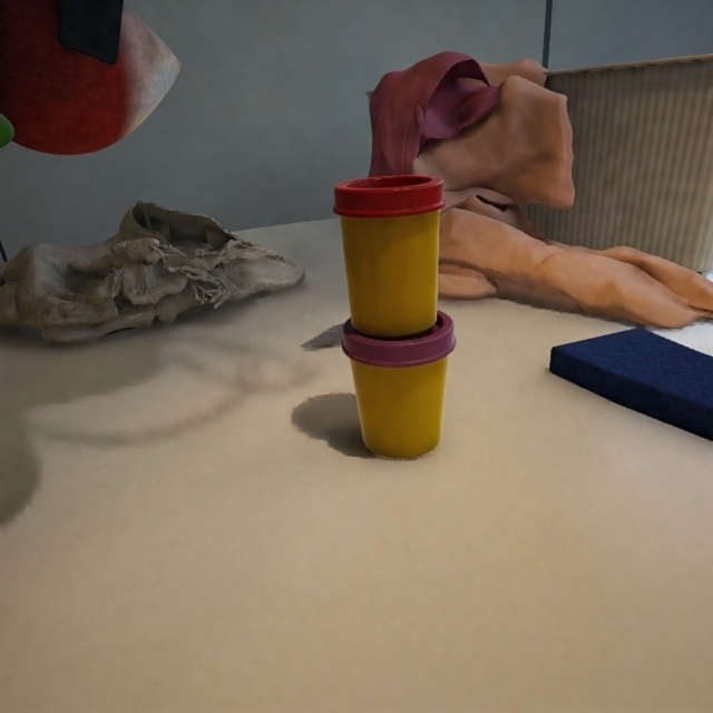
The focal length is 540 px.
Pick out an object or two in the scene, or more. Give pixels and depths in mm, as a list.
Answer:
- blue sponge (614, 373): 265 mm
- peach towel (653, 291): 369 mm
- grey cloth (139, 260): 397 mm
- maroon towel (419, 109): 422 mm
- clay tub (388, 265): 202 mm

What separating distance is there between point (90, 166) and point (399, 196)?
0.917 meters

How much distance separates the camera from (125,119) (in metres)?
0.238

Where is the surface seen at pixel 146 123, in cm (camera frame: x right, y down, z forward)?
(-35.3, -39.2, 91.4)

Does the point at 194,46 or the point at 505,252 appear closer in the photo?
the point at 505,252

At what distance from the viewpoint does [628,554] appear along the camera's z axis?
0.181 m

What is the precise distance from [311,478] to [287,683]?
0.091 m

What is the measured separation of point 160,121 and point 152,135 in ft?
0.089

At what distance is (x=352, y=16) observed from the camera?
0.887m

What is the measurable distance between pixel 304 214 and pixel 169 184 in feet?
0.791

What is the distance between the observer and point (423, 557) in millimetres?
186

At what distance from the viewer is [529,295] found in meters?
0.426

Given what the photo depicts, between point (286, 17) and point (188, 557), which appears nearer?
point (188, 557)

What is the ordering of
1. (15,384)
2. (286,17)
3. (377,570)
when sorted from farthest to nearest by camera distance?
(286,17) → (15,384) → (377,570)

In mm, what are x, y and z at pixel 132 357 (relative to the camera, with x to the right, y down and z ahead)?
(-151, 0, 365)

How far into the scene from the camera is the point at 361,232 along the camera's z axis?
20.0 centimetres

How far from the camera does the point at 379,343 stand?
0.692 ft

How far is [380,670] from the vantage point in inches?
5.88
